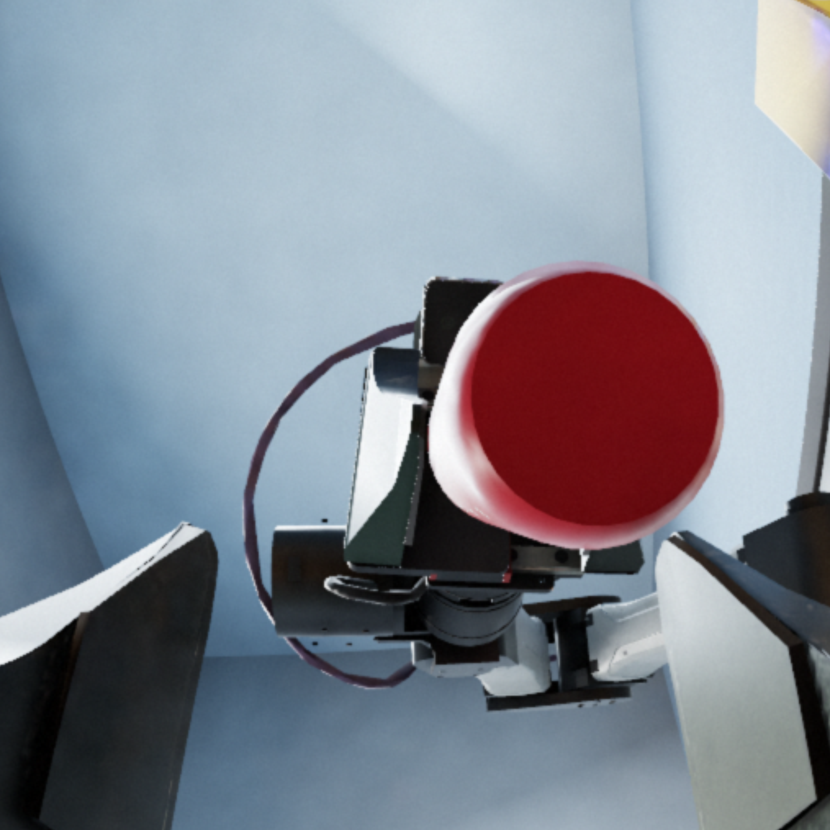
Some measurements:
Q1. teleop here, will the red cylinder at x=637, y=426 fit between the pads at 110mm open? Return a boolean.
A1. true

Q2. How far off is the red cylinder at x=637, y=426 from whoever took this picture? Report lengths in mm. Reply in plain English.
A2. The range from the camera to the red cylinder at x=637, y=426 is 148mm.

